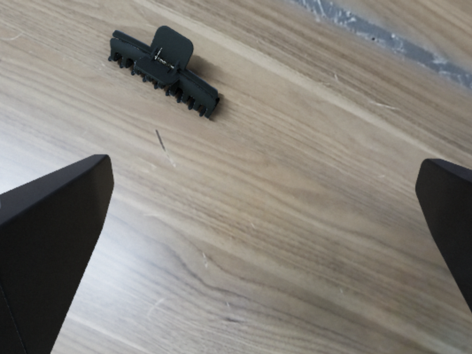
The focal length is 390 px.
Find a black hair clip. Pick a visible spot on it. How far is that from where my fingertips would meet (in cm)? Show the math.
Where the fingertips would meet: pixel (262, 174), depth: about 11.2 cm
Black hair clip: pixel (167, 68), depth: about 33.0 cm
Forward = object depth - fingertip depth = 33.0 - 11.2 = 21.8 cm
Right of the fingertips: about -5.5 cm
Down from the fingertips: about -9.0 cm
Straight-line distance = sqrt(forward^2 + right^2 + down^2) = sqrt(21.8^2 + (-5.5)^2 + (-9.0)^2) = 24.2 cm
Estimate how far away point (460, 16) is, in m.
0.42
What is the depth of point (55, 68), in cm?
35.6
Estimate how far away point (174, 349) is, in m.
0.34
